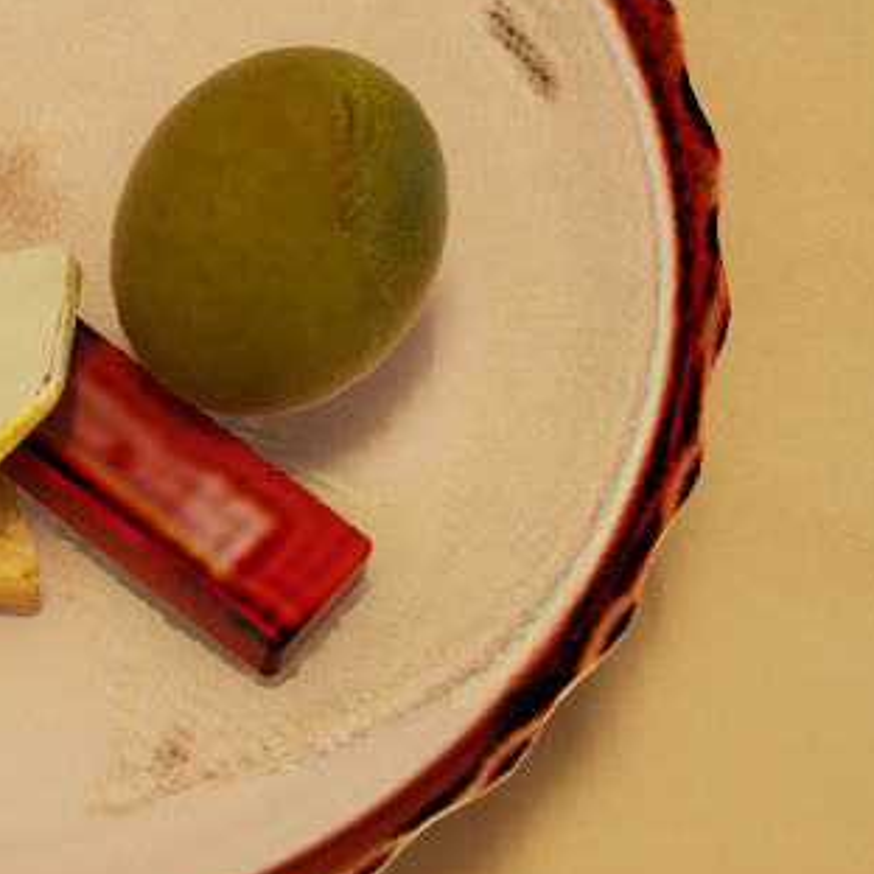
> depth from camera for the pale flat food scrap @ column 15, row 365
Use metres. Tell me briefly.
Somewhere near 0.309 m.
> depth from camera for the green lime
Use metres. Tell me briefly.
Somewhere near 0.296 m.
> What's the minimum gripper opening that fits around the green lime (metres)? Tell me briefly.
roughly 0.044 m
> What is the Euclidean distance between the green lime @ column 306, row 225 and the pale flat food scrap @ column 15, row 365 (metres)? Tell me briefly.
0.045 m or so.
